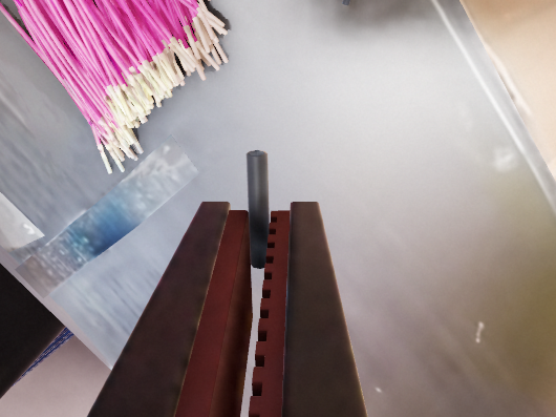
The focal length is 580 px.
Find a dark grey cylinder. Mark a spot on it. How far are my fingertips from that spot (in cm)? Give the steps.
Where the fingertips would meet: at (260, 272), depth: about 9.5 cm
Dark grey cylinder: at (261, 178), depth: about 8.8 cm
Forward = object depth - fingertip depth = 8.8 - 9.5 = -0.7 cm
Right of the fingertips: about 0.1 cm
Down from the fingertips: about -1.5 cm
Straight-line distance = sqrt(forward^2 + right^2 + down^2) = sqrt((-0.7)^2 + 0.1^2 + (-1.5)^2) = 1.7 cm
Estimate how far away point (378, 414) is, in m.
0.35
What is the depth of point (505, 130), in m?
0.27
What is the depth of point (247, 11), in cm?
26.8
